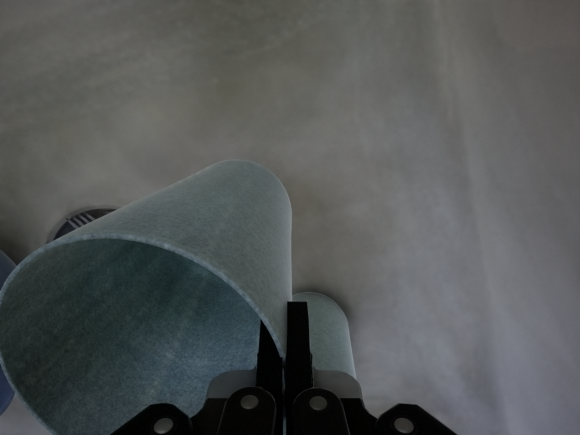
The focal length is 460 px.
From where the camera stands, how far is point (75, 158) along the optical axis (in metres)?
0.319

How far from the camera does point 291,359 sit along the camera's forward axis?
0.123 m

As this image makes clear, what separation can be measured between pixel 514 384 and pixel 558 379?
0.250ft

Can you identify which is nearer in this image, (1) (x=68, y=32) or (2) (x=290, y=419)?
(2) (x=290, y=419)

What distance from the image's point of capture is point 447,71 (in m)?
0.225

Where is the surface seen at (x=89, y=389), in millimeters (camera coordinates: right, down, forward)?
(-71, 61, 165)

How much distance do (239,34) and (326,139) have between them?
8.1 cm

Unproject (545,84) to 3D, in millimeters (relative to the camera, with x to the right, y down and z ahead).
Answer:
(76, -40, 138)

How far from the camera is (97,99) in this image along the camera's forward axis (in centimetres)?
29.8

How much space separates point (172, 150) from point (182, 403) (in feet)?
0.593

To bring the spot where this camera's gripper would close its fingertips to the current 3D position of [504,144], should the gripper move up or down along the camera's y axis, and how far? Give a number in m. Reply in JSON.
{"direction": "up", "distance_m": 0.065}

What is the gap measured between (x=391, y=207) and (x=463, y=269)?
5.9 cm

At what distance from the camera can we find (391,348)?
350 mm

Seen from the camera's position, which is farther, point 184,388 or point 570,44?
point 184,388

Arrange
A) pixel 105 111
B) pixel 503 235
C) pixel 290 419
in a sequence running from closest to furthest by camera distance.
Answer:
pixel 290 419, pixel 503 235, pixel 105 111

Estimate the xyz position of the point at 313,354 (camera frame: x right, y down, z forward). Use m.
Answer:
(0.013, 0.078, 0.263)

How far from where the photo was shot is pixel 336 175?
0.988 ft

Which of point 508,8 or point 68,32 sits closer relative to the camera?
point 508,8

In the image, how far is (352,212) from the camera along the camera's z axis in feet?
1.017

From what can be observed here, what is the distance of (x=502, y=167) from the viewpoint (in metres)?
0.189

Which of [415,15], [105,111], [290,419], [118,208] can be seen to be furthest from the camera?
[118,208]

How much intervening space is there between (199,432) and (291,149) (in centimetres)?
21.5

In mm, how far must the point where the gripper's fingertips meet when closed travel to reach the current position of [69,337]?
79

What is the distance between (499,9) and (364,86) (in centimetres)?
12.2

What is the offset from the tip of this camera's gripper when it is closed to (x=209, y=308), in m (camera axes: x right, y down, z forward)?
(-0.037, 0.007, 0.067)

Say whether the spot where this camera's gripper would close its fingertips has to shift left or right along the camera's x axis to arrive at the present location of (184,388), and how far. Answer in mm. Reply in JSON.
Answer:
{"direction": "left", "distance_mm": 40}

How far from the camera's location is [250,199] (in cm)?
17.8
